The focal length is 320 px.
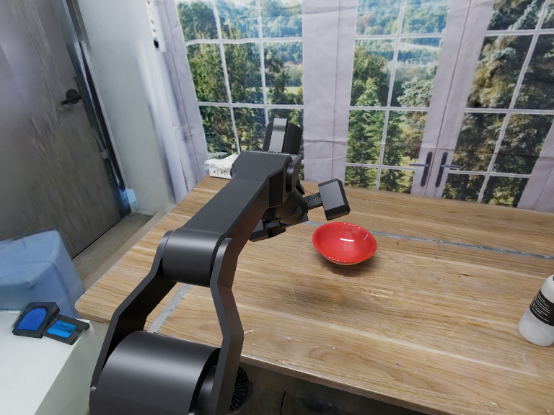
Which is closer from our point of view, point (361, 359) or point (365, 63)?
point (361, 359)

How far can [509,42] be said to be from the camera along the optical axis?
83.6 centimetres

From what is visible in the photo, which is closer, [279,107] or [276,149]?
[276,149]

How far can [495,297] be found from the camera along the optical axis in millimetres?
727

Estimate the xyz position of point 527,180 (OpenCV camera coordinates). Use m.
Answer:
(0.798, -0.086, 1.004)

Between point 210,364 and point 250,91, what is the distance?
99.8 cm

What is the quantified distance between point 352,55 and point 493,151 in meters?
0.53

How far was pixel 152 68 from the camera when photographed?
1.95m

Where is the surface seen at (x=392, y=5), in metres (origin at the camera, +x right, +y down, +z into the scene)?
(0.309, -0.543, 0.847)

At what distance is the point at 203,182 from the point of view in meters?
1.20

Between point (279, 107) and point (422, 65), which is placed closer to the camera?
point (422, 65)

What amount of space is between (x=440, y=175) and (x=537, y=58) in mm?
391

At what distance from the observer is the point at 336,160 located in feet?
3.71

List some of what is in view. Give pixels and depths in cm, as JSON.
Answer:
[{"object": "red bowl", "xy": [347, 248], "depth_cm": 85.7}, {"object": "white box", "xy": [223, 173], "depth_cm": 120.4}]

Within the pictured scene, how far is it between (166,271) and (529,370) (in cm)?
70.3

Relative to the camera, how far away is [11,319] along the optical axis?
134.0 cm

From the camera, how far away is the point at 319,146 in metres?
1.12

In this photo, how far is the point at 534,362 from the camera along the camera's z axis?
597mm
